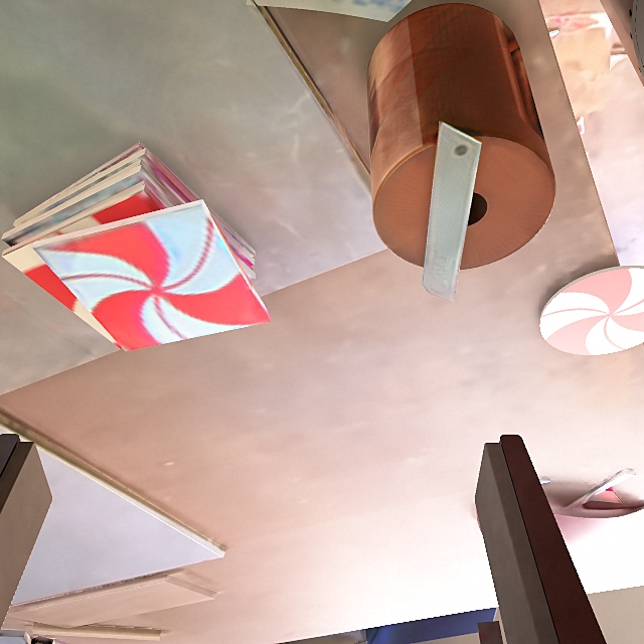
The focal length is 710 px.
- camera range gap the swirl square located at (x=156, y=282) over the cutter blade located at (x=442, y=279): 2.5 inches.
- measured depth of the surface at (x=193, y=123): 14.5 inches.
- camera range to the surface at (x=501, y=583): 5.0 inches.
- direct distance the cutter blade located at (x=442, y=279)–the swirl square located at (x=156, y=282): 6.5 inches.
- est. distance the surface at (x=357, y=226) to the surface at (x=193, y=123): 4.6 inches.
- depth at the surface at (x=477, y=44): 12.3 inches.
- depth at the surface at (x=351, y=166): 15.4 inches.
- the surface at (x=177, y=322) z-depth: 17.0 inches.
